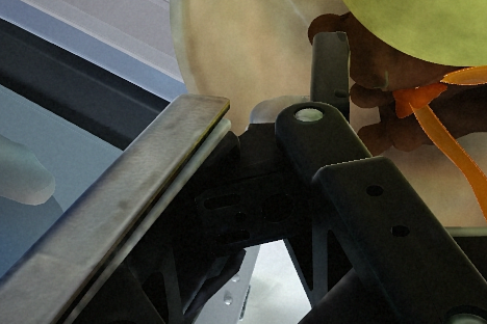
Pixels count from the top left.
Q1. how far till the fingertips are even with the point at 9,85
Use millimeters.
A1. Approximately 131 millimeters.

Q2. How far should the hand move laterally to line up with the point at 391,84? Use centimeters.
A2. Roughly 1.1 centimeters left for the point at 391,84.

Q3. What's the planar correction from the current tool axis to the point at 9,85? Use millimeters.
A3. Go 168 millimeters left and 70 millimeters down.

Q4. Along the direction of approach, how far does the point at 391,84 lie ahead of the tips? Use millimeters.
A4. Roughly 13 millimeters ahead of the tips.

